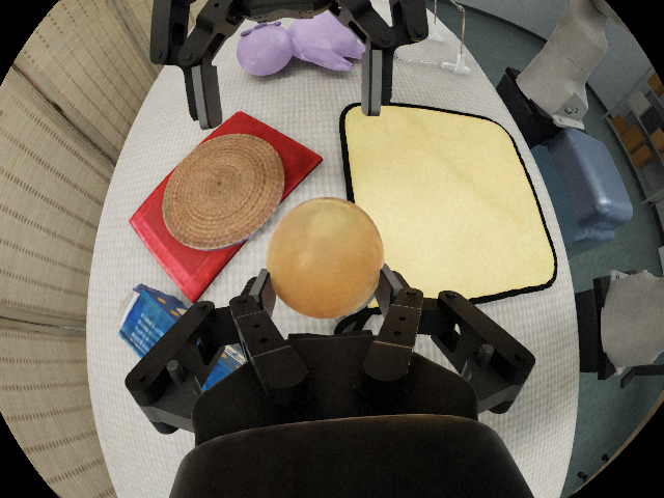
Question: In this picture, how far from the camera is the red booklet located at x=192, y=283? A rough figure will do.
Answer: 24cm

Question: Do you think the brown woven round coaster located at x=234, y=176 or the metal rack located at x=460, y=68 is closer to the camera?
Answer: The brown woven round coaster

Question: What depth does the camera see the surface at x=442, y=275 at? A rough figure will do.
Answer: 25cm

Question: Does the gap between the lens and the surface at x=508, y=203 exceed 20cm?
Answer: Yes

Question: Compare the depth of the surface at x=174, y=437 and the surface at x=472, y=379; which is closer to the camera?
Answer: The surface at x=472, y=379

